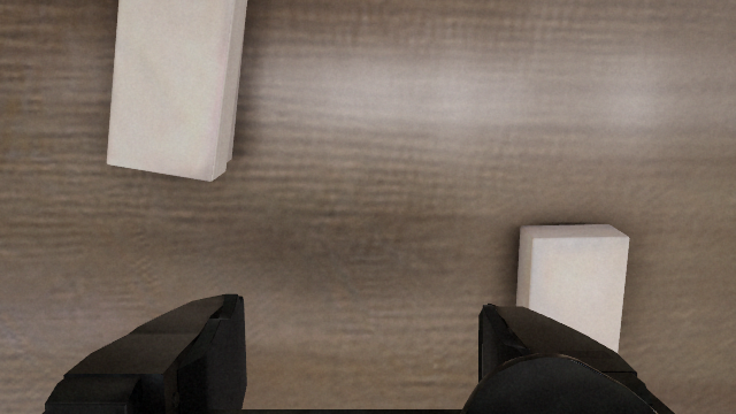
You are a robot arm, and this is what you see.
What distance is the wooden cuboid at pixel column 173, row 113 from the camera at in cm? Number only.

14.5

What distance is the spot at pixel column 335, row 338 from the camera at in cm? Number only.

19.4

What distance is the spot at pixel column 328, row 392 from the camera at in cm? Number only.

19.9

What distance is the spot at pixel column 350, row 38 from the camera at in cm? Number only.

17.0

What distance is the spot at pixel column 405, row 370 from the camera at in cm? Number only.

19.6

